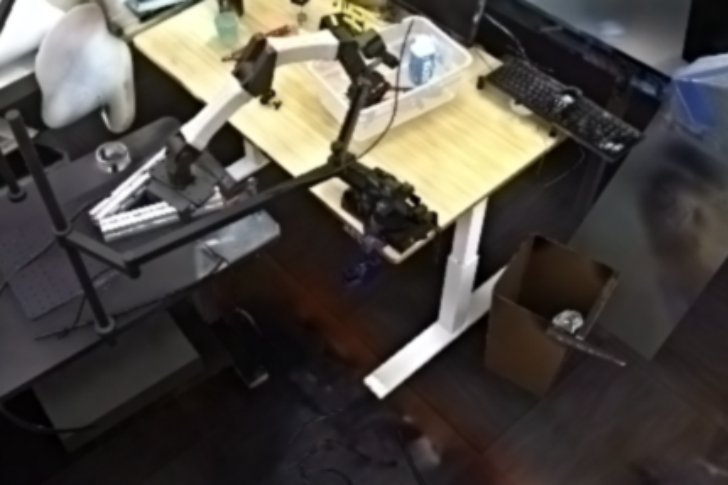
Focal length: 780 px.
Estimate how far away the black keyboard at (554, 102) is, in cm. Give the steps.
True size ≈ 43.2 cm
Opposite edges: (498, 67), (629, 149)
Size in pixels = sqrt((629 - 498)^2 + (149 - 67)^2) = 155 px
Depth = focal length * true size / size in pixels = 780 * 43.2 / 155 = 217.4 cm
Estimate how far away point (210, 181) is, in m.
2.080
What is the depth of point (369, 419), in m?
2.485
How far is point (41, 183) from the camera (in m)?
1.471
